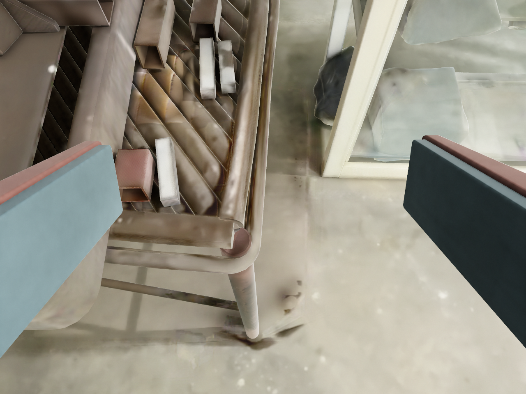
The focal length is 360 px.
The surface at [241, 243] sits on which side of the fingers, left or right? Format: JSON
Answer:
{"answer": "left"}
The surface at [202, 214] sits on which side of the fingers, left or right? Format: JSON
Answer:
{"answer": "left"}
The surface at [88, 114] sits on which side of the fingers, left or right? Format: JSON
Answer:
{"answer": "left"}
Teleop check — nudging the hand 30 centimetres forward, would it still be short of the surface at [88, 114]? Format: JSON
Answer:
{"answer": false}
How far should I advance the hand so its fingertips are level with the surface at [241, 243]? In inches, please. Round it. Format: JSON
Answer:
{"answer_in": 6}
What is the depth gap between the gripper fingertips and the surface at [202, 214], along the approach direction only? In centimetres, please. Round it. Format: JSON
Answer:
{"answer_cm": 16}
